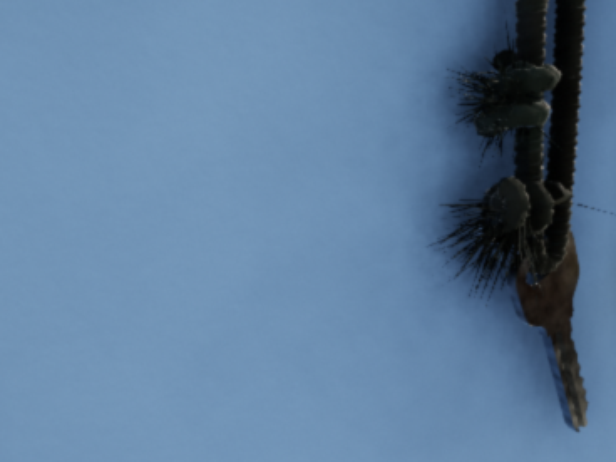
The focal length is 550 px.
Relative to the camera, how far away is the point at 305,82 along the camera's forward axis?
0.099m

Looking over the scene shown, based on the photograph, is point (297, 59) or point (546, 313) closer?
point (297, 59)

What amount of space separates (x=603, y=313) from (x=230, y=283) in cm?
10.2

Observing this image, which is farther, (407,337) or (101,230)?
(407,337)

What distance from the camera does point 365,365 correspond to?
0.397 ft

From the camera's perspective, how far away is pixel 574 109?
0.111m

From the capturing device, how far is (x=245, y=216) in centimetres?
10.0

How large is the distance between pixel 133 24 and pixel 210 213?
3.4 centimetres

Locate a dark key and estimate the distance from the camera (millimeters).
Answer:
(526, 223), 111 millimeters

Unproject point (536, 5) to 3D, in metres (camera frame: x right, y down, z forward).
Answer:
(0.040, -0.040, 0.102)

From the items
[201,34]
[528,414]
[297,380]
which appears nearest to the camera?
[201,34]

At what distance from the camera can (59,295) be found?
0.289 ft

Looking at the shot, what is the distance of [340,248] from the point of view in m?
0.111

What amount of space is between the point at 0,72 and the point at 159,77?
2.4cm

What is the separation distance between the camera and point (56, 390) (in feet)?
0.302

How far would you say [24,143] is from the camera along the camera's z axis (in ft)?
0.263

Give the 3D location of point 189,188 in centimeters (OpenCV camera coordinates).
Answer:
(-2.1, -0.7, 9.4)
